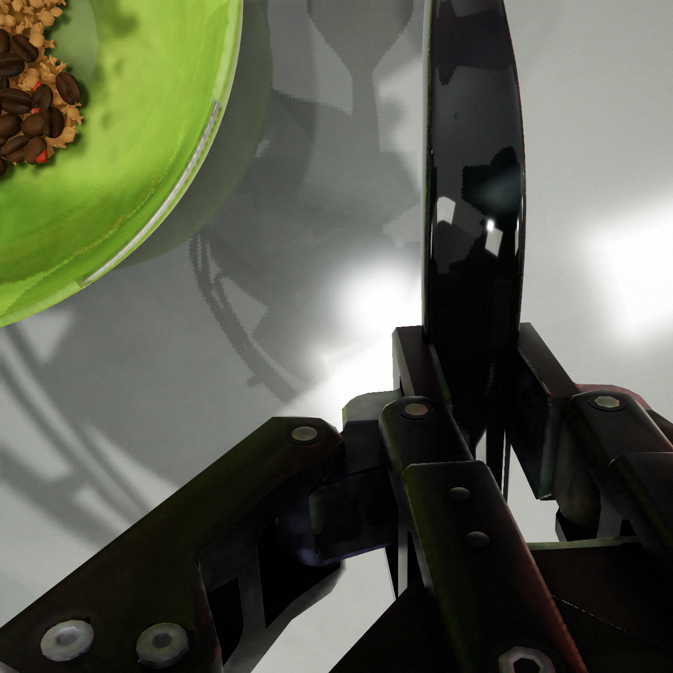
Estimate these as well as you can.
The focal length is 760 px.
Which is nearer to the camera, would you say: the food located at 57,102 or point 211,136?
point 211,136

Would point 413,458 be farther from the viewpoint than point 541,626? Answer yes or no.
yes

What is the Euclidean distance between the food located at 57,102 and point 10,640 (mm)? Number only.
234

